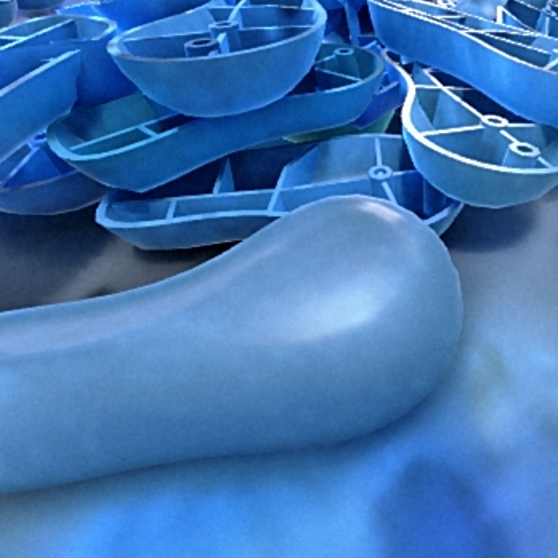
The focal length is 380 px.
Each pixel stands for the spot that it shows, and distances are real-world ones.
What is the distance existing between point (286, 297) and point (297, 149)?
0.05 meters

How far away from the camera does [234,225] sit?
0.08 metres

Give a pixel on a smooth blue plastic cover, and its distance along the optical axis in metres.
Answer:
[276, 363], 0.051 metres

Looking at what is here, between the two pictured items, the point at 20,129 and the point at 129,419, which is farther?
the point at 20,129

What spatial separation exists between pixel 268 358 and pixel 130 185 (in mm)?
46

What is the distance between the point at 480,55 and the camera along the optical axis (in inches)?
2.61

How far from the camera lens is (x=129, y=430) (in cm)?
5.7

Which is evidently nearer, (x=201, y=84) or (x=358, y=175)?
(x=201, y=84)

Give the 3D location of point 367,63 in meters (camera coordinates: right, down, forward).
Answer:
(0.025, -0.060, 0.096)

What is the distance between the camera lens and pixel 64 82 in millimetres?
81

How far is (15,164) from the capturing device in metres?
0.12

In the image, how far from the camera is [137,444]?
0.193 ft

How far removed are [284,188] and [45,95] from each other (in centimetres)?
4.1

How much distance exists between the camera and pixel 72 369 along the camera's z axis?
2.23 inches

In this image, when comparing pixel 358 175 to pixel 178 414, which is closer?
pixel 178 414

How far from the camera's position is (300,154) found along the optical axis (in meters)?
0.09

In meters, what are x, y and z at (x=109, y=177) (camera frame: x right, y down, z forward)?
(-0.026, -0.019, 0.077)

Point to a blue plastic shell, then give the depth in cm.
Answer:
(541, 61), 6.6 cm
